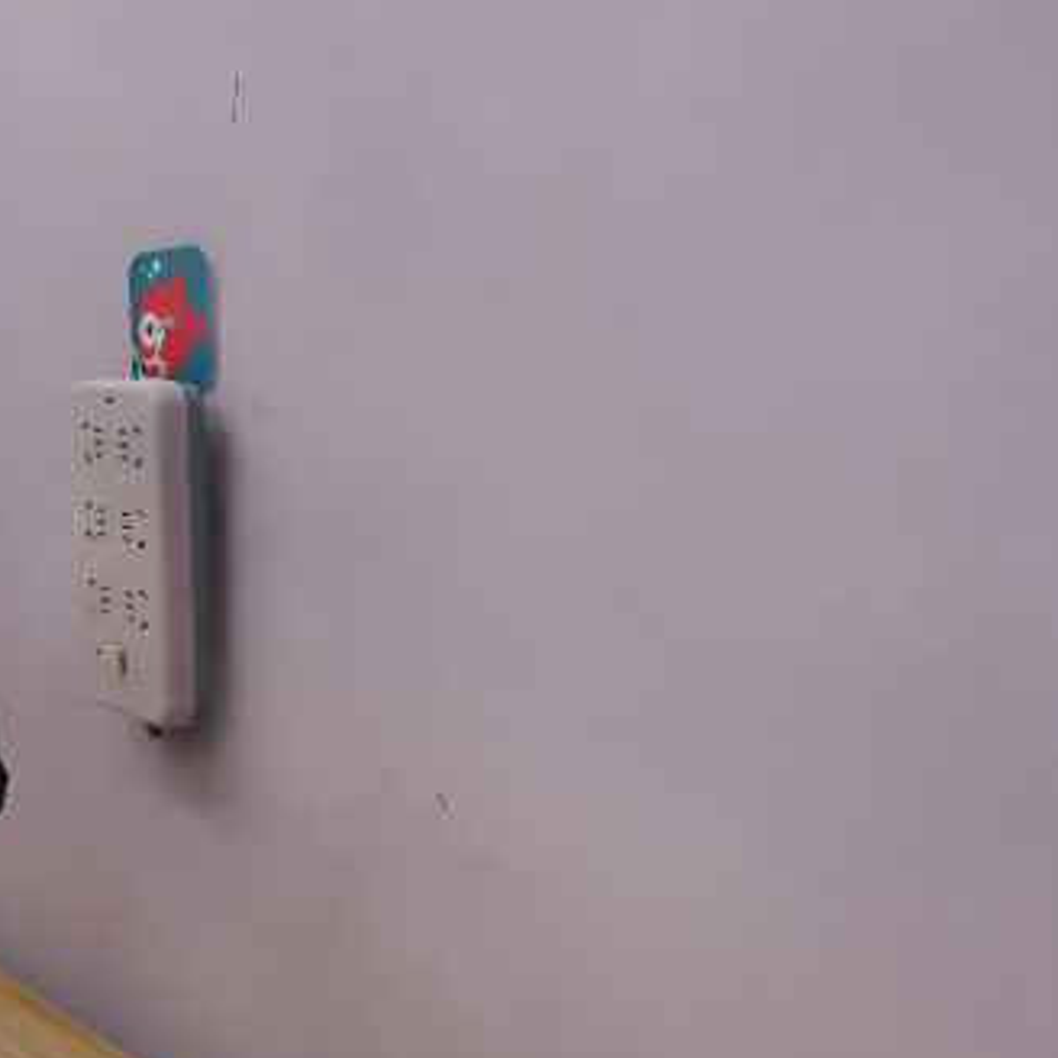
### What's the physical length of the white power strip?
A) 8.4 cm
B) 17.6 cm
B)

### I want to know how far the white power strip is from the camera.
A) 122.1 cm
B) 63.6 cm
B)

